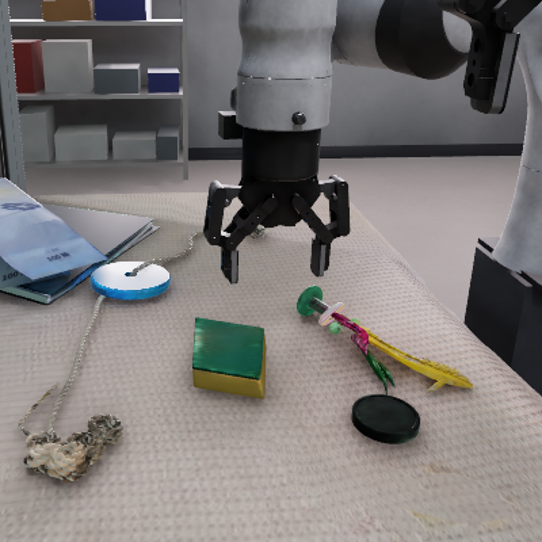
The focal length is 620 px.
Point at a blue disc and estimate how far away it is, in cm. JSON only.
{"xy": [156, 277], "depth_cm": 80.8}
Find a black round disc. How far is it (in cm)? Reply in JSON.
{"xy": [382, 415], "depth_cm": 55.0}
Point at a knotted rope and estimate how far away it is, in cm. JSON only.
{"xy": [94, 443], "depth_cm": 50.3}
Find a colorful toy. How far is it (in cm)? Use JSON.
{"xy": [305, 306], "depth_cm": 73.2}
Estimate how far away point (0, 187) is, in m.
0.888
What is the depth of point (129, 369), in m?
0.635
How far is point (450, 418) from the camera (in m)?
0.561
